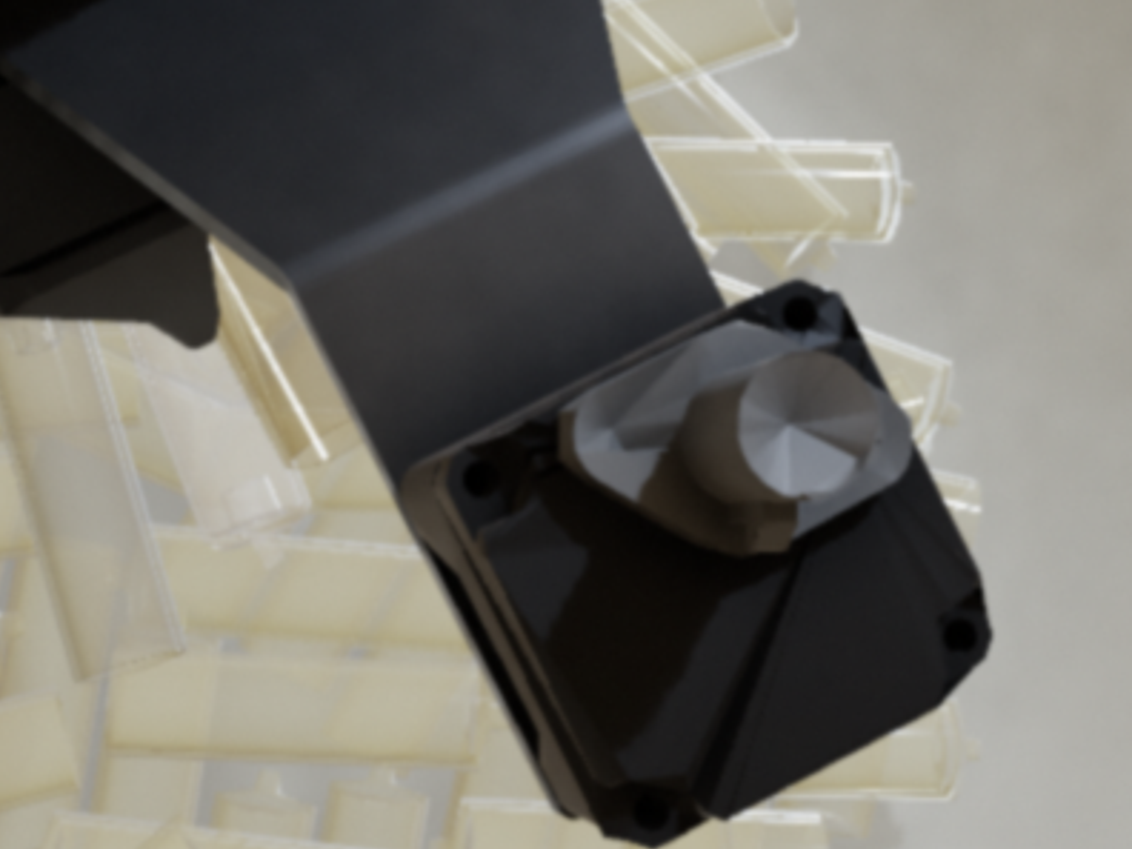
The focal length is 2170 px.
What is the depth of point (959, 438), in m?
0.328
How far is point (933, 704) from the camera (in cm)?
12.4
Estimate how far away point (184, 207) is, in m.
0.141
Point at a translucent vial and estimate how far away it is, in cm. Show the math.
Pixel: (867, 207)
Endpoints: (778, 239), (780, 140)
Size in pixels = sqrt((780 - 778)^2 + (239 - 140)^2) = 99 px
Physical size: about 1.4 cm
Distance = focal length * physical size / size in pixels = 2170 * 1.4 / 99 = 30.7 cm
